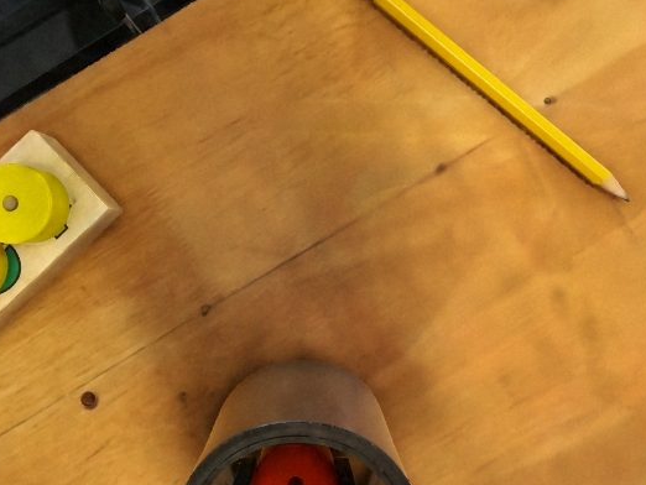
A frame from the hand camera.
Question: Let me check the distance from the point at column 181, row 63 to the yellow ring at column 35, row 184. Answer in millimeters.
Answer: Roughly 90 mm.

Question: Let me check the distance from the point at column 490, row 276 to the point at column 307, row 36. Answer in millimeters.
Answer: Roughly 158 mm.

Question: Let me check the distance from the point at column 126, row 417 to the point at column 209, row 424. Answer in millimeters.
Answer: Roughly 44 mm.

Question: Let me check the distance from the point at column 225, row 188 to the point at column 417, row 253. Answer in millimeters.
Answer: Roughly 106 mm.

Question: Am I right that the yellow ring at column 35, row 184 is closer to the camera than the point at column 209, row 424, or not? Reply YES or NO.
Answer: YES.

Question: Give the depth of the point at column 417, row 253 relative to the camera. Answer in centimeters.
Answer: Roughly 15.0 cm.

